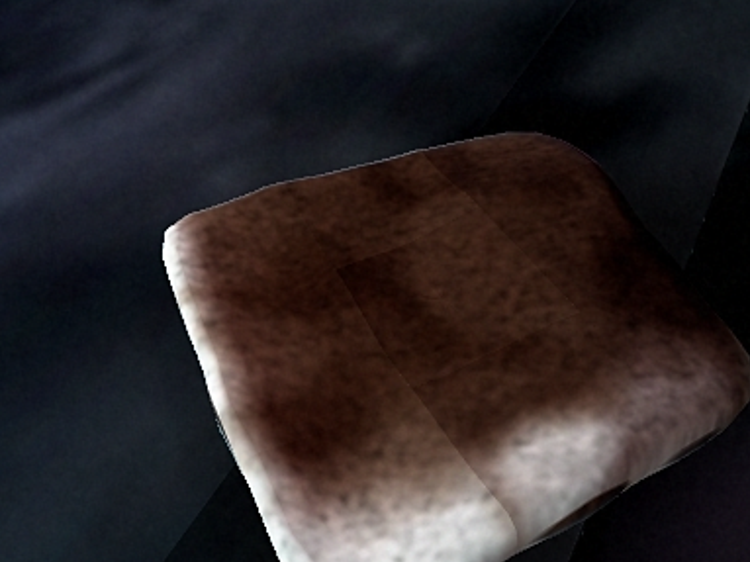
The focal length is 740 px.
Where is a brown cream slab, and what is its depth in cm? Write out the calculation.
Location: (488, 378)
Endpoints: (229, 448), (665, 249)
Apparent size = √((665 − 229)² + (448 − 249)²) = 479 px
Actual size ≈ 8.7 cm
Depth = focal length × actual size ÷ apparent size = 740 × 8.7 ÷ 479 = 13.4 cm
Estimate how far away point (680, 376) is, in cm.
12.2
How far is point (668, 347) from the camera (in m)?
0.127
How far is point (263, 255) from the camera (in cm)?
14.7
